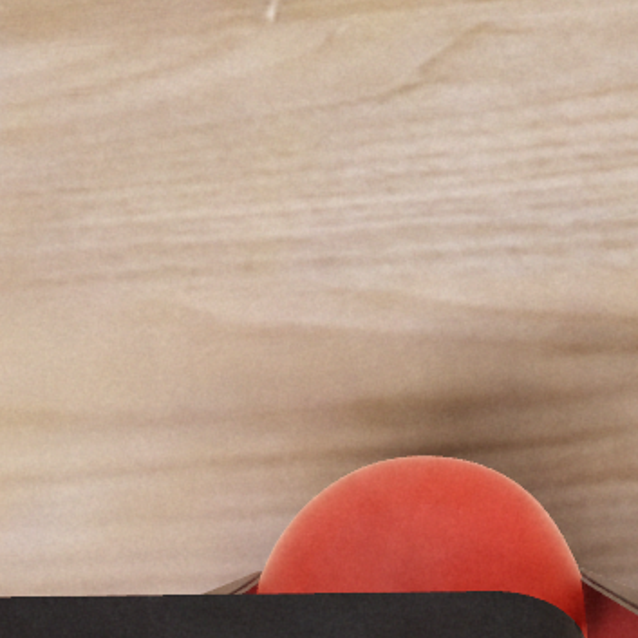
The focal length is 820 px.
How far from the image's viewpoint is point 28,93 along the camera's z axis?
0.801ft

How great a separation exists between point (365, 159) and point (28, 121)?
0.314 feet

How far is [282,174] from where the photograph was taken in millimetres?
228

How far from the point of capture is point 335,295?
0.217 meters

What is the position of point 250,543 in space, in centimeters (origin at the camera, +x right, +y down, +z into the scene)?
(-1.5, 5.1, 20.4)

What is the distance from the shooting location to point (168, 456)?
21.2 centimetres

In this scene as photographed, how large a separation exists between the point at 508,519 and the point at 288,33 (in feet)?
0.537

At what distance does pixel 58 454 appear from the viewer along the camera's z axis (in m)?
0.215

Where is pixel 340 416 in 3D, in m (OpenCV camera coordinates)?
(0.006, 0.023, 0.209)

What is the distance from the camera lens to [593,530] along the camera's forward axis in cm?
19.5

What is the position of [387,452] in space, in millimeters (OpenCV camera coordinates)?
(17, 32, 205)

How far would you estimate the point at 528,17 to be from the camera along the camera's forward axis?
0.234m

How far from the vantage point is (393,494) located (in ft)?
0.447

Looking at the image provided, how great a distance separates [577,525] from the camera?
0.196m
